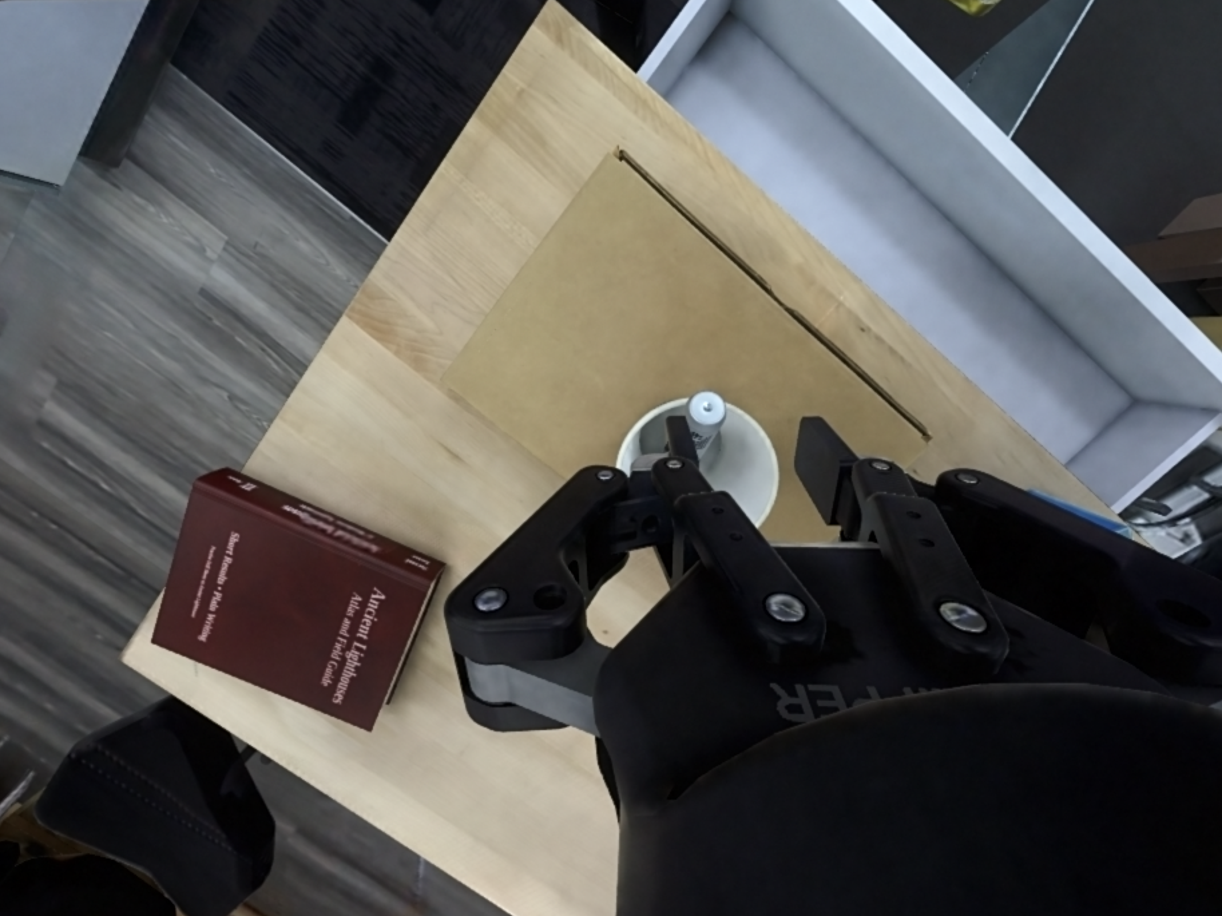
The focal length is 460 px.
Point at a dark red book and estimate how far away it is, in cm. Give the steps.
Pixel: (285, 564)
Endpoints: (175, 549), (413, 646)
Span in the image = sqrt((413 - 175)^2 + (646 - 549)^2) = 257 px
Physical span ≈ 24.9 cm
Distance = focal length * physical span / span in the image = 460 * 24.9 / 257 = 44.6 cm
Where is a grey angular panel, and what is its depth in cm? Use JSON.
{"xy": [1032, 51], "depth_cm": 71.9}
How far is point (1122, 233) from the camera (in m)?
1.18
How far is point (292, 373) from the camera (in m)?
1.35
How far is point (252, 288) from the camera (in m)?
1.30
